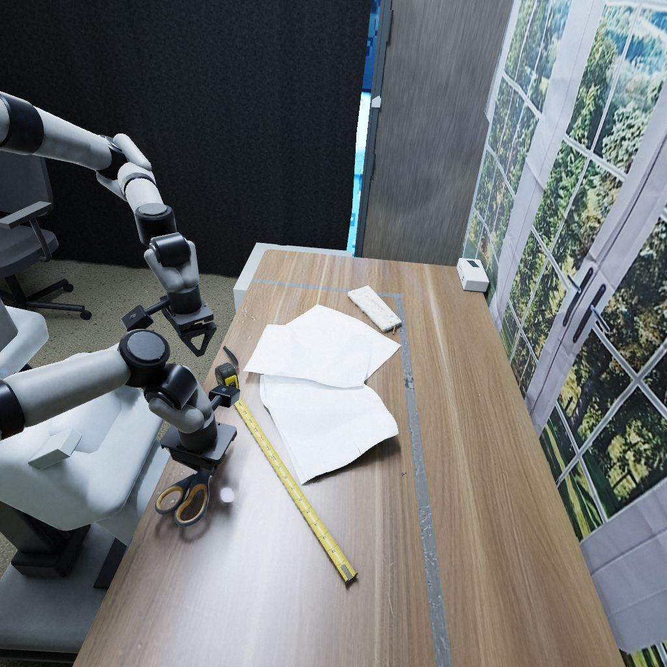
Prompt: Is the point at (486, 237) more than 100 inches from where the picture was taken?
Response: No.

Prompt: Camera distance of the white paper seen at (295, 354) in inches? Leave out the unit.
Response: 38.6

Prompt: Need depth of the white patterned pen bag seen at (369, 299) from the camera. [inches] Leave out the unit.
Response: 46.0

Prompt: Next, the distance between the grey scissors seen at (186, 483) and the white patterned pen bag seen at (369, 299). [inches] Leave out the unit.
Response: 27.8

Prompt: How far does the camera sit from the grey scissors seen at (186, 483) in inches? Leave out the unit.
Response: 26.2

